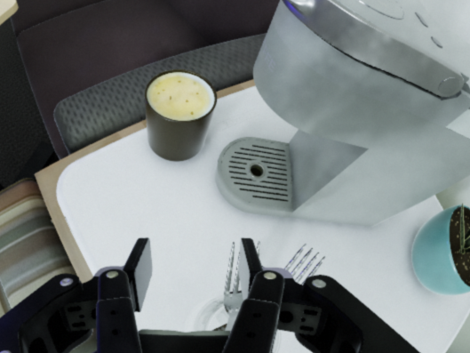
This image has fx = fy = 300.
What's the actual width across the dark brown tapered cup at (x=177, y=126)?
approx. 8.0 cm

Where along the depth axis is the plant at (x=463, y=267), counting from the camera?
approx. 33.7 cm

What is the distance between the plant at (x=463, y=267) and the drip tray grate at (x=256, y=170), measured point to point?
approx. 36.4 cm

